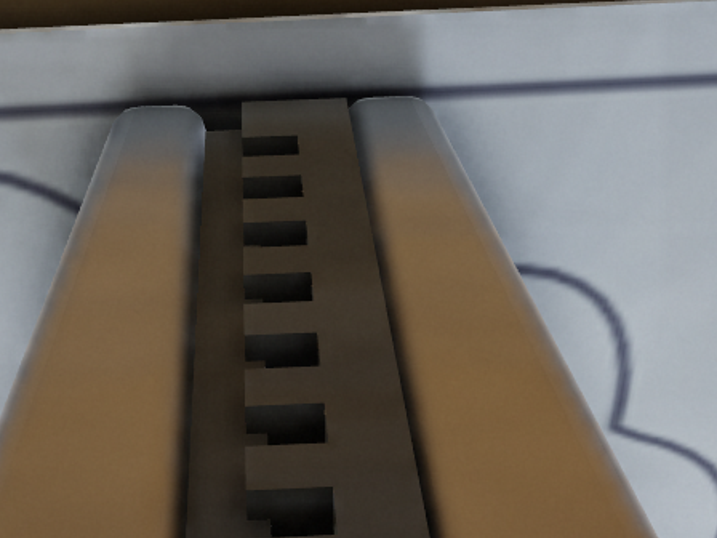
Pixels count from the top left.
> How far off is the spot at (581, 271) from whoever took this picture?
Estimated at 7.5 cm.
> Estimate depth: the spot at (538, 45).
6.5 cm or so.
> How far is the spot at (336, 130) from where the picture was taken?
About 6.1 cm.
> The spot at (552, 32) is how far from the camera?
That's 6.5 cm.
